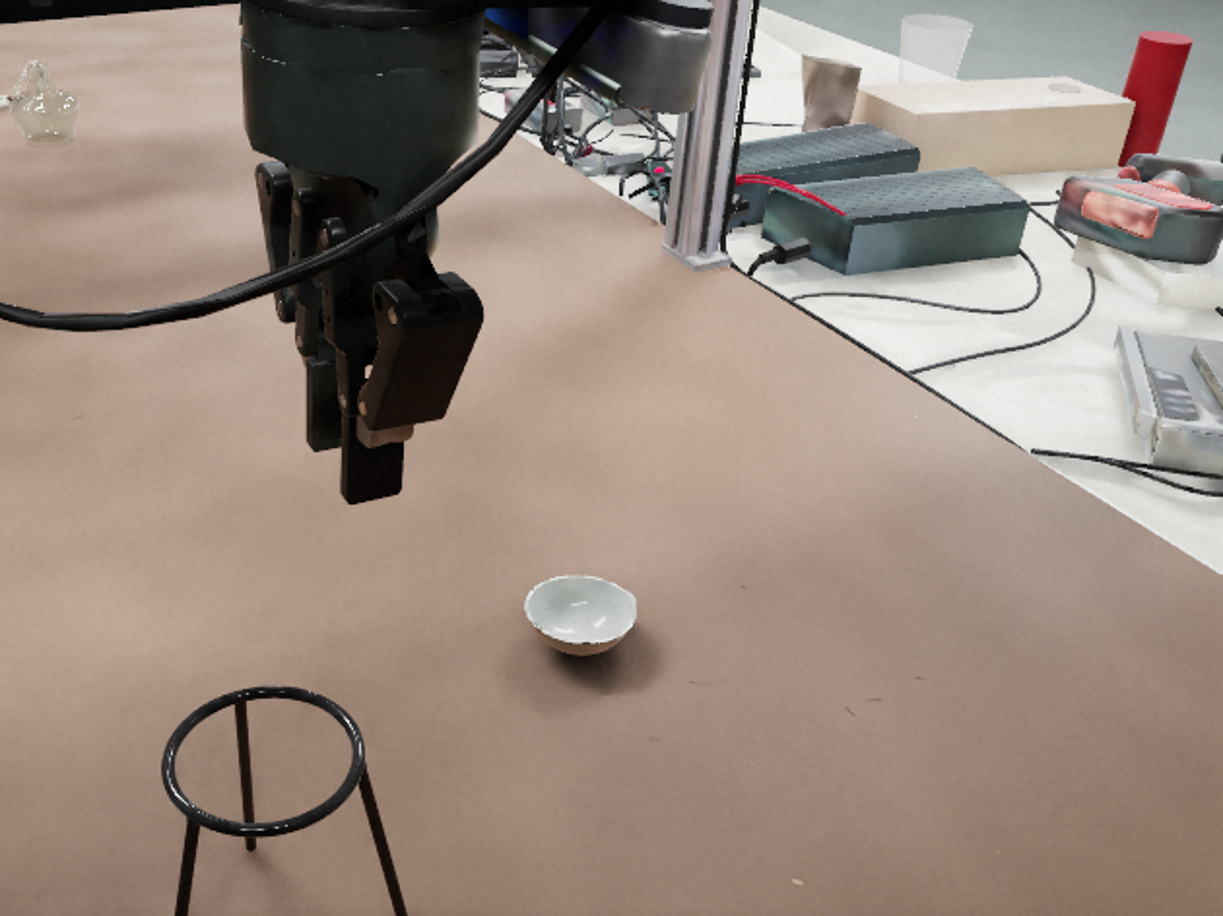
[INFO] grip width for the white bowl at <585, 606>: 0.2 feet.
[INFO] direct distance the clear glass vessel at <51, 119>–the white bowl at <585, 606>: 3.3 feet.
[INFO] distance camera to the red tin at <1154, 61>: 4.9 feet.
